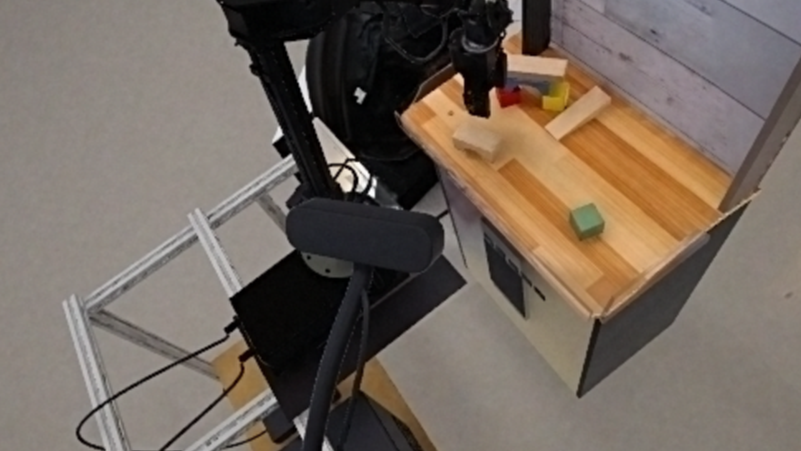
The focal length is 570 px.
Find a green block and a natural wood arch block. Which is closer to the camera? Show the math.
Green block: pixel (583, 228), depth ≈ 66.4 cm
Natural wood arch block: pixel (492, 141), depth ≈ 75.8 cm
Depths: 66.4 < 75.8
Closer to the camera: green block
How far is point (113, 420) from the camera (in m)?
0.687
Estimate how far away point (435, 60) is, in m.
1.054
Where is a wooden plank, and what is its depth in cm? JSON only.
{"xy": [547, 68], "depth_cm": 74.2}
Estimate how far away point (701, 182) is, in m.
0.686
